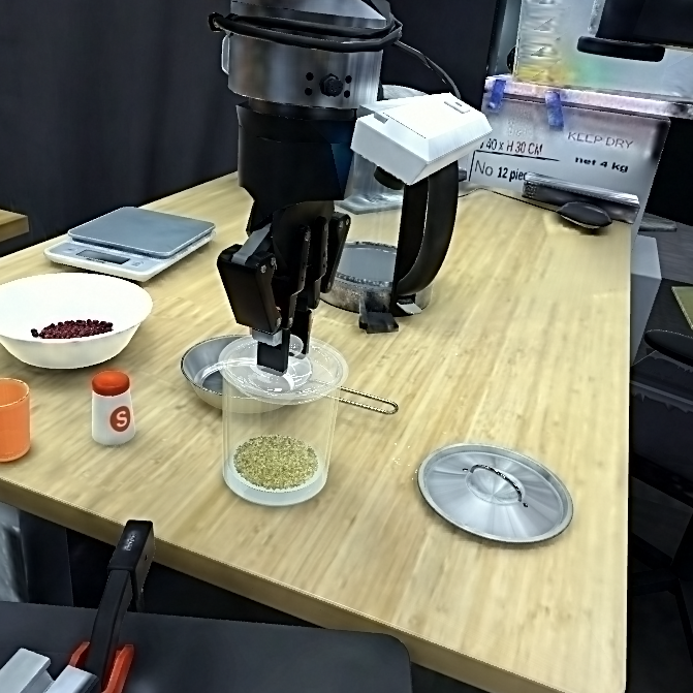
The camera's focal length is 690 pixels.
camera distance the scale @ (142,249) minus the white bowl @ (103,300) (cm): 14.4
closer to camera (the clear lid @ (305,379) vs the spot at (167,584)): clear lid @ (305,379)
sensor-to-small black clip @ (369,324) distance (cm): 77.6
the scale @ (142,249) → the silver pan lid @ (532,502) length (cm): 57.3
